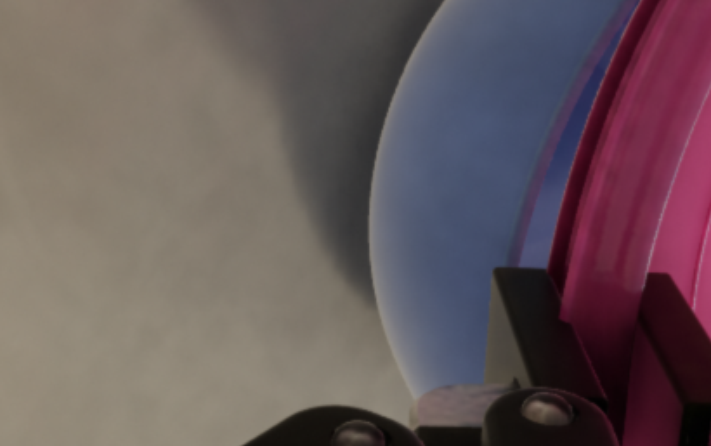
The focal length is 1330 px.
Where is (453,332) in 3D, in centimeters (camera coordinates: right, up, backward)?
(1.6, -1.8, -21.4)

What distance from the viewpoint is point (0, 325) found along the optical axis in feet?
0.769

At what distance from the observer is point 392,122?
24.0cm

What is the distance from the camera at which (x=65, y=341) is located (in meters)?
0.243

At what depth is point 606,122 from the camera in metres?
0.161

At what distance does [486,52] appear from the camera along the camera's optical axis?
0.215 metres

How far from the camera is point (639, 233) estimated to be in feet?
0.496

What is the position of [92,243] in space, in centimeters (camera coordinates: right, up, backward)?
(-4.8, -0.4, -24.0)

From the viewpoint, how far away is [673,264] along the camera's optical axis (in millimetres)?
178

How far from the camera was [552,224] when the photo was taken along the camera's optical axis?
1.000 ft

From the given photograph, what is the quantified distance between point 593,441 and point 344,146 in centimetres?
15.5

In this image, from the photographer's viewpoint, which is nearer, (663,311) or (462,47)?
(663,311)

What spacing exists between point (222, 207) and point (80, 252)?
0.030 metres

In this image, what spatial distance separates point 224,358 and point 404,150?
6.4cm

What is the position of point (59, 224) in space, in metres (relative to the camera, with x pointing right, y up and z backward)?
(-0.053, 0.000, -0.235)

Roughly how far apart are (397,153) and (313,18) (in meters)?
0.037

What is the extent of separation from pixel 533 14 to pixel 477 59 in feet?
0.040

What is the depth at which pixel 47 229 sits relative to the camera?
0.234m

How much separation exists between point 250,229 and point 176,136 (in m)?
0.027
